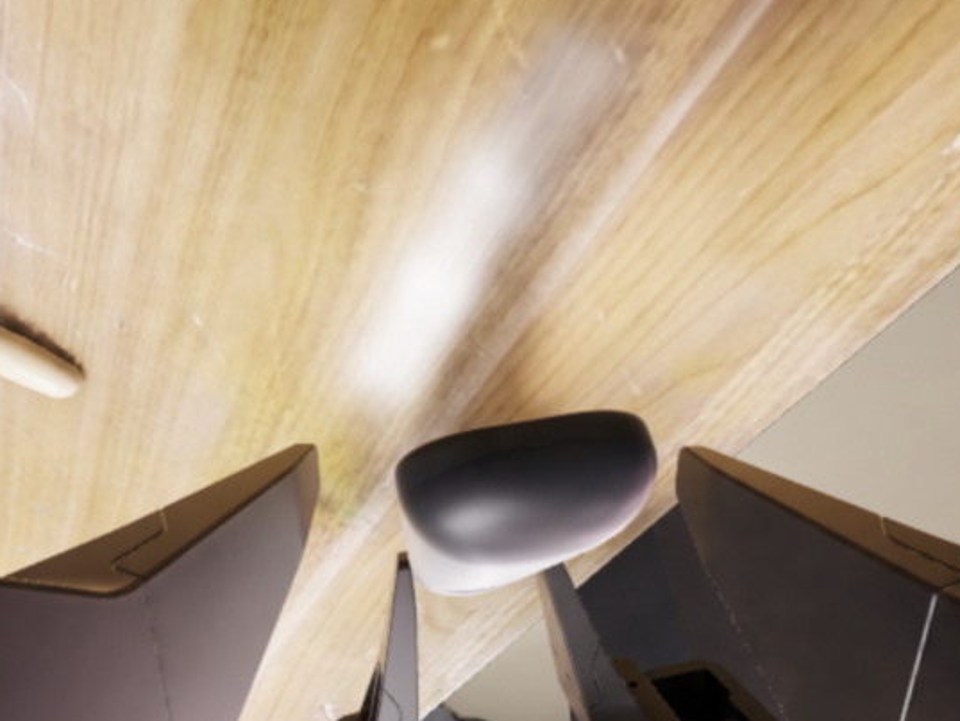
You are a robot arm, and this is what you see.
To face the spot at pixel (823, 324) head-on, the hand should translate 13 cm to the right and 1 cm up.
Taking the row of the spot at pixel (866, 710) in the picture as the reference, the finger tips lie above it.
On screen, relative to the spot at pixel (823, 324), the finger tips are lower.
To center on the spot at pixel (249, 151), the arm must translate left.
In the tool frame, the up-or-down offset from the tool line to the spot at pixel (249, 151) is 7 cm up.
